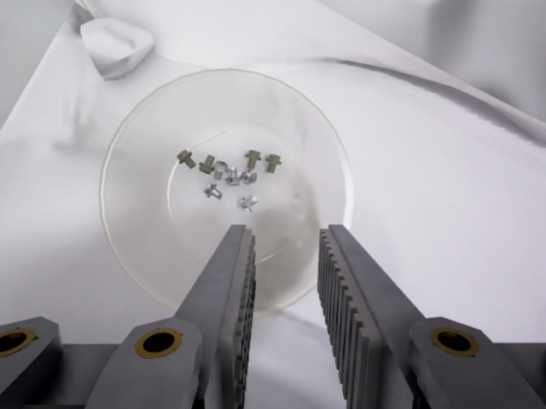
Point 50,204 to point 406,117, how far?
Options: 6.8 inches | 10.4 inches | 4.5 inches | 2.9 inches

6.8 inches

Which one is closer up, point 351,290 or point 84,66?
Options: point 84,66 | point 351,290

point 351,290

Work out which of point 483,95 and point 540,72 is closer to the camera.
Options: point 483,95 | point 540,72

point 483,95

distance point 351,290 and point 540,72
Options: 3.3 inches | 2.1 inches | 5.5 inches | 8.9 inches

8.9 inches

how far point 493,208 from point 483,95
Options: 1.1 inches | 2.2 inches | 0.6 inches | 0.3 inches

2.2 inches

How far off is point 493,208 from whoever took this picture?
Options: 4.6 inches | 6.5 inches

6.5 inches

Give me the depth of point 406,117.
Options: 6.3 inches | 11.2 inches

6.3 inches

